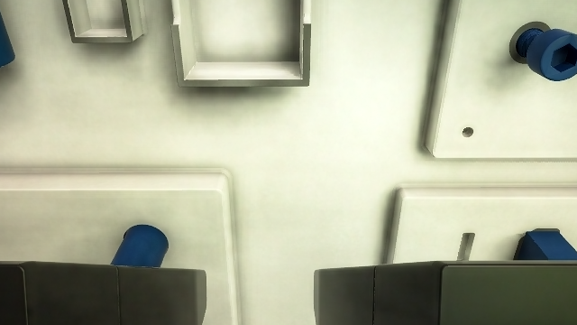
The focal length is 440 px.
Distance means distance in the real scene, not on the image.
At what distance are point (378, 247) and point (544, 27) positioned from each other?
98mm

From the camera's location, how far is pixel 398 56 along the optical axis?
0.146m

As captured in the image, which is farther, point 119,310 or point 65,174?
point 65,174

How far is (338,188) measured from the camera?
168 millimetres

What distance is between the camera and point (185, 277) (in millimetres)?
94

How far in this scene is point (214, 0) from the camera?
13.7 cm

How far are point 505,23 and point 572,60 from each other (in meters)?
0.022

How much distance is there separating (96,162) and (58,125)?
1.8 centimetres

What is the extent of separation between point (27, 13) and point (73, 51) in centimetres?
1.7

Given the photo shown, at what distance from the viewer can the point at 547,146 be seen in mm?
152

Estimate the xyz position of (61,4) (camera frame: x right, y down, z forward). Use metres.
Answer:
(-0.071, -0.050, 0.137)

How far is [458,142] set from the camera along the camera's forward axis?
0.493 ft

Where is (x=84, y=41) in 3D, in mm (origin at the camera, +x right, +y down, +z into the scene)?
(-61, -36, 129)

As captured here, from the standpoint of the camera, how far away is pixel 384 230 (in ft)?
0.583

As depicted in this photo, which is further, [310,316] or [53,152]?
[310,316]

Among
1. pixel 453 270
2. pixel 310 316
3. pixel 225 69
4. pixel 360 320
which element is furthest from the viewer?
pixel 310 316

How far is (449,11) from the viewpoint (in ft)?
0.450
